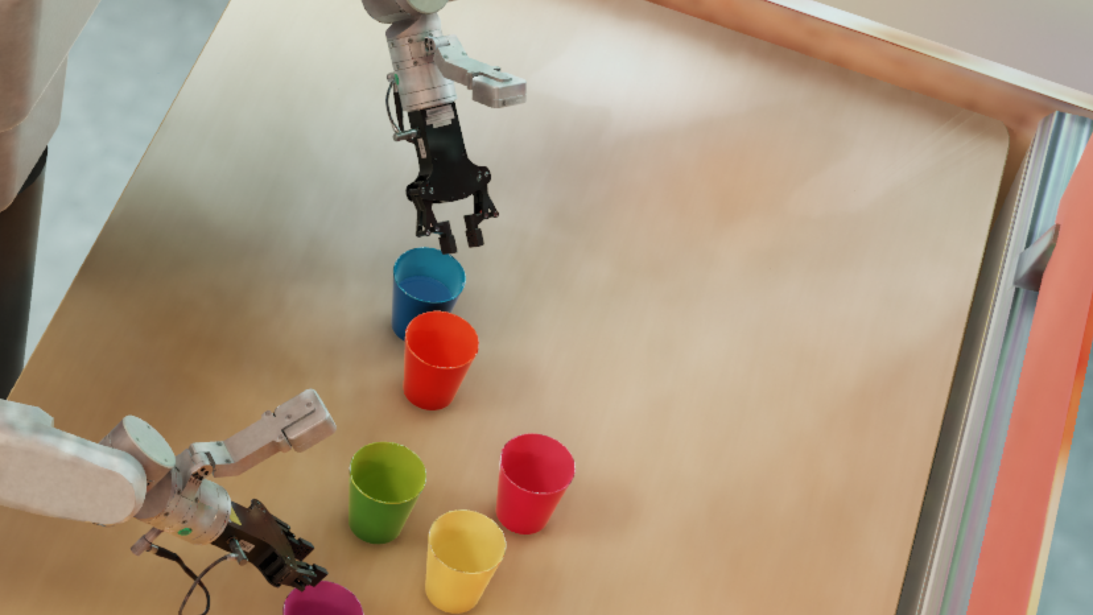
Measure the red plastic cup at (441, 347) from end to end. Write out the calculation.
Physical size ≈ 9.9 cm
Opposite edges: (438, 409), (443, 311)
Size in the image = √((443 − 438)² + (409 − 311)²) = 98 px
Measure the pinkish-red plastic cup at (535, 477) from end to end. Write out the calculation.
Physical size ≈ 9.8 cm
Opposite edges: (532, 533), (539, 434)
Size in the image = √((539 − 532)² + (533 − 434)²) = 99 px
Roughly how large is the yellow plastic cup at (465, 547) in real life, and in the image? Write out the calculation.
Physical size ≈ 9.8 cm
Opposite edges: (462, 612), (468, 510)
Size in the image = √((468 − 462)² + (612 − 510)²) = 102 px
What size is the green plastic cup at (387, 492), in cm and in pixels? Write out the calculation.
Physical size ≈ 9.8 cm
Opposite edges: (387, 442), (387, 542)
Size in the image = 542 − 442 = 100 px
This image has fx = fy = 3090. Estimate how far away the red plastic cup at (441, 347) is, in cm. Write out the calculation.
Distance from the camera = focal length × physical size ÷ size in the image = 3090 × 9.9 ÷ 98 = 312.2 cm
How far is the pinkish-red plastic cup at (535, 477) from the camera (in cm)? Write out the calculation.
Distance from the camera = focal length × physical size ÷ size in the image = 3090 × 9.8 ÷ 99 = 305.9 cm
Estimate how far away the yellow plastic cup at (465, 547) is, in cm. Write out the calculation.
Distance from the camera = focal length × physical size ÷ size in the image = 3090 × 9.8 ÷ 102 = 296.9 cm
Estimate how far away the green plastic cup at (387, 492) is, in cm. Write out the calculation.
Distance from the camera = focal length × physical size ÷ size in the image = 3090 × 9.8 ÷ 100 = 302.8 cm
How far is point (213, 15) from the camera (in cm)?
449.2
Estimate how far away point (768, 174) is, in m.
3.44
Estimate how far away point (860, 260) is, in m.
3.38
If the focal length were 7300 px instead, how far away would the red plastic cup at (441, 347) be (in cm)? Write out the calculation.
Distance from the camera = focal length × physical size ÷ size in the image = 7300 × 9.9 ÷ 98 = 737.4 cm
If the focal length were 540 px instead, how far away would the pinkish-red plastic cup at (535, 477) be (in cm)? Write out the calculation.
Distance from the camera = focal length × physical size ÷ size in the image = 540 × 9.8 ÷ 99 = 53.5 cm
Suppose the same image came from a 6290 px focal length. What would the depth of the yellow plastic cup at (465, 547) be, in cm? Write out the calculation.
Distance from the camera = focal length × physical size ÷ size in the image = 6290 × 9.8 ÷ 102 = 604.3 cm
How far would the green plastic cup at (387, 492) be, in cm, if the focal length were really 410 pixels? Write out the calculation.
Distance from the camera = focal length × physical size ÷ size in the image = 410 × 9.8 ÷ 100 = 40.2 cm
